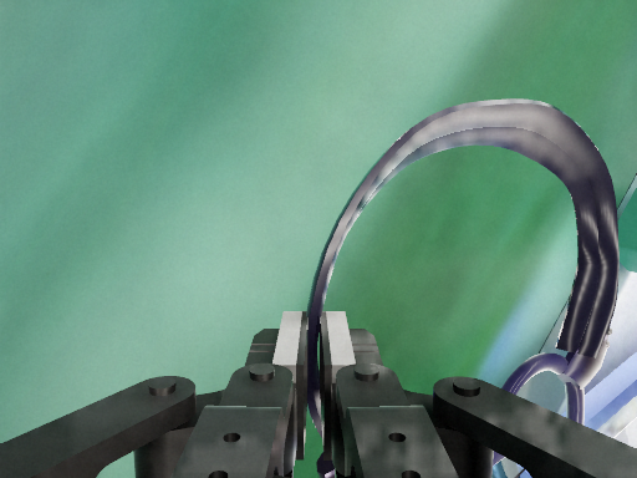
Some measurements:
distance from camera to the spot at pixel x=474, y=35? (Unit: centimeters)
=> about 30.0 cm
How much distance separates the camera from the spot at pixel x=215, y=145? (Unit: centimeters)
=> about 24.1 cm
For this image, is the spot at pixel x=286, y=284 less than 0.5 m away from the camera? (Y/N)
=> Y
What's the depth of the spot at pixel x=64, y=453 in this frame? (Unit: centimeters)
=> about 8.6 cm
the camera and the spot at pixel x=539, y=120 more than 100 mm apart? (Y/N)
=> Y
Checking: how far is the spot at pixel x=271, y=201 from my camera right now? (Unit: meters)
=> about 0.255 m
